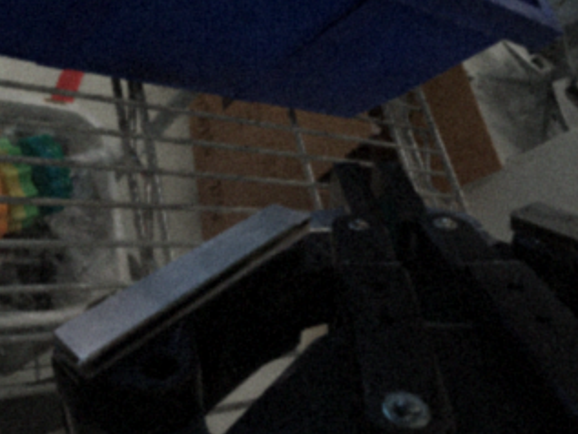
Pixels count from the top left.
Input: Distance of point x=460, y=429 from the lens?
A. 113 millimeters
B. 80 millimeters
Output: B.
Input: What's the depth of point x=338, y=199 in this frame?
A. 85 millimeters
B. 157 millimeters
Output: B.
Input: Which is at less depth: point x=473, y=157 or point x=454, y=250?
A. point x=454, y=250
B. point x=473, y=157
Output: A.
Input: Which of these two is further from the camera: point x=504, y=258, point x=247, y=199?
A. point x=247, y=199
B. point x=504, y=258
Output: A.
